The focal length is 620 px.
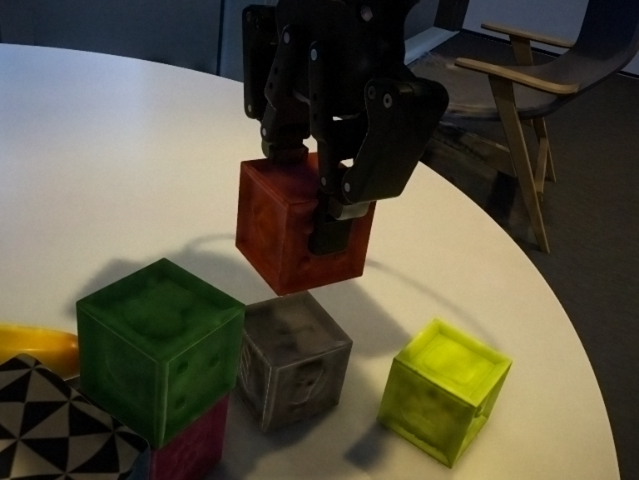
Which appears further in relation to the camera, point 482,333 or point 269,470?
point 482,333

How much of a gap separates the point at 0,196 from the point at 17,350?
0.780ft

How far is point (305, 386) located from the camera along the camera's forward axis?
36.2 cm

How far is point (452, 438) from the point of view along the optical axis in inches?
14.10

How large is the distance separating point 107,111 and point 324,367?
488 millimetres

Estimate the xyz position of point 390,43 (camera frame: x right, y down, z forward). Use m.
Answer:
(0.030, -0.083, 0.261)

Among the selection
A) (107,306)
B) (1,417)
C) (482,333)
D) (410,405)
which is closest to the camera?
(1,417)

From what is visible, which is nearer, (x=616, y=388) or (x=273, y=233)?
(x=273, y=233)

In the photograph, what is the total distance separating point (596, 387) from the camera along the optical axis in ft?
1.463

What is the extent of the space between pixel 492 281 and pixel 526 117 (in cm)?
158.8

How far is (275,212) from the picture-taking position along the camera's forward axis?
313mm

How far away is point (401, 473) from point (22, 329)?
0.763 feet

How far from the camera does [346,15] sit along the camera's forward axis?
10.23 inches

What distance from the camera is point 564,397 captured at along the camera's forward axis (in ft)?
1.416

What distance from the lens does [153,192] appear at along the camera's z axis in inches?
22.81

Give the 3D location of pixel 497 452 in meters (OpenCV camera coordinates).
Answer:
(0.110, 0.130, 0.381)

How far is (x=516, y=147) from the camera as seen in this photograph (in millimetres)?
2008

